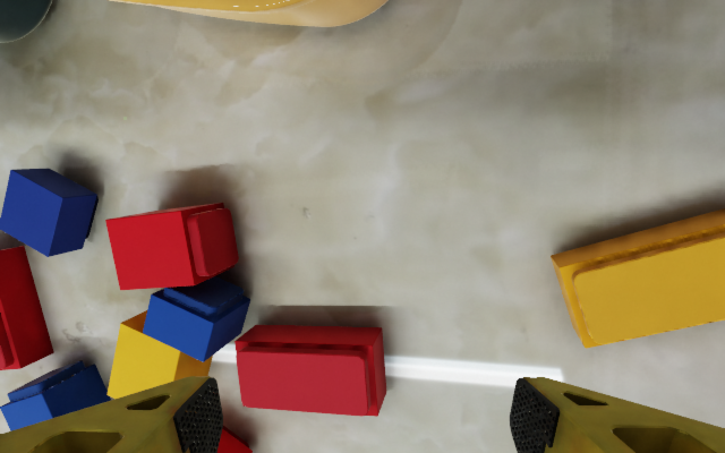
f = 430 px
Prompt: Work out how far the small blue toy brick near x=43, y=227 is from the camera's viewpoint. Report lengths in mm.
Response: 205 millimetres.

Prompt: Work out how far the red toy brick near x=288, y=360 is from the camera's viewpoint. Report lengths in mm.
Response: 183 millimetres.

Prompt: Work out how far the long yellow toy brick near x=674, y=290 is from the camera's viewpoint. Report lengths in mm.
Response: 143 millimetres.

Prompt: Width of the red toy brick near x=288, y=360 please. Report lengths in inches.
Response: 1.4 inches.

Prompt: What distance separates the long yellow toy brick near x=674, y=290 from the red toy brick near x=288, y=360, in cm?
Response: 14.5 centimetres.

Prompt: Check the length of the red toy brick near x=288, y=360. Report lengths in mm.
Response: 65 millimetres.

